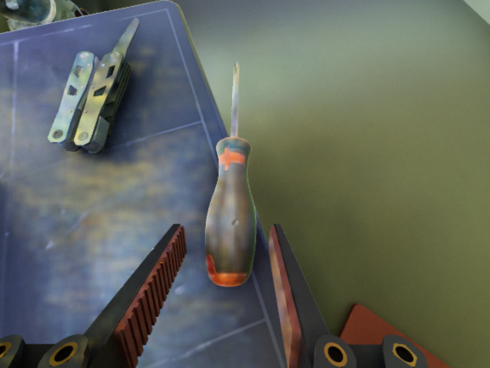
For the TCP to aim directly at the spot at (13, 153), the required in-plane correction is 209 millimetres to the left and 47 millimetres up.
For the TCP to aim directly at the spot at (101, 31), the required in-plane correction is 164 millimetres to the left and 178 millimetres up.
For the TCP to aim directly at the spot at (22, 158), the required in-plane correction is 198 millimetres to the left and 43 millimetres up.
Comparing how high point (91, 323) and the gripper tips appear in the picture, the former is lower.
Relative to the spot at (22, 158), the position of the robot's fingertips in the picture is lower.
